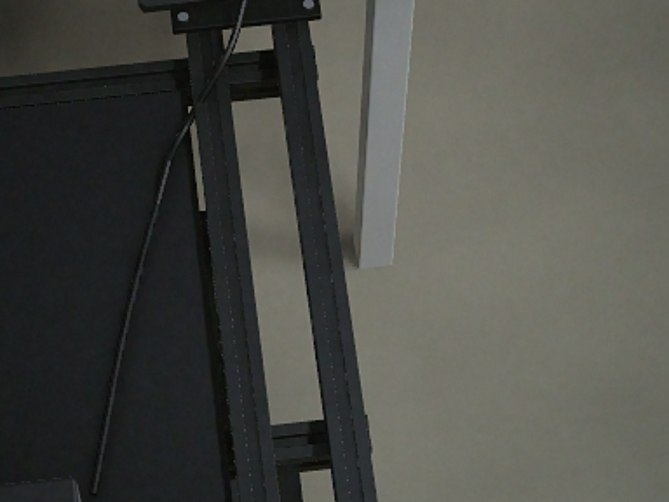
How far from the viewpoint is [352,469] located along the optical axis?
1.76m

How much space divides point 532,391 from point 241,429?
910 mm

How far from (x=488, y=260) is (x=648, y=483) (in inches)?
12.82

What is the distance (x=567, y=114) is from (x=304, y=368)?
466 millimetres

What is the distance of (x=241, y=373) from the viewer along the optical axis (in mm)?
1799

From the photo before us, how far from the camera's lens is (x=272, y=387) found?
103.49 inches

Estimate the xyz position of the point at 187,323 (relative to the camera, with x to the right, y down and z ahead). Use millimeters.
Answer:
(-116, 57, 1839)

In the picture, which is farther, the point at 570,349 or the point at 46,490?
the point at 570,349

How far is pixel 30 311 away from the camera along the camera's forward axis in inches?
72.55

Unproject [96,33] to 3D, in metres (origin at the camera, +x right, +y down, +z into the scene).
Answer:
(-0.291, -0.265, 2.862)

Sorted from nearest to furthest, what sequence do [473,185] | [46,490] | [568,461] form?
1. [46,490]
2. [568,461]
3. [473,185]

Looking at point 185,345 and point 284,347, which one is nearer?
point 185,345

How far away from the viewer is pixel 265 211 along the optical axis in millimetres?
2742

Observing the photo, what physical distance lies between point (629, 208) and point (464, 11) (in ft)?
1.10

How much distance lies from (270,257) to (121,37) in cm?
35.9

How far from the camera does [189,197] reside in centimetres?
189.1

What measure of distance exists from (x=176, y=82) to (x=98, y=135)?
83 millimetres

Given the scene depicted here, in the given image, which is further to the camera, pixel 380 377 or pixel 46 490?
pixel 380 377

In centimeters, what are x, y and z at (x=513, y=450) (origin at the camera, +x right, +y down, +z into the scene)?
(19.8, 22.1, 259.6)

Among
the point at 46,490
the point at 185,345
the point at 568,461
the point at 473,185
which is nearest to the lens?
the point at 46,490

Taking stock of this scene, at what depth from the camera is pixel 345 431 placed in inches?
69.98

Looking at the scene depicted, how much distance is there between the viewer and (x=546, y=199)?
275.8cm

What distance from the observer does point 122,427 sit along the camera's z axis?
5.897ft
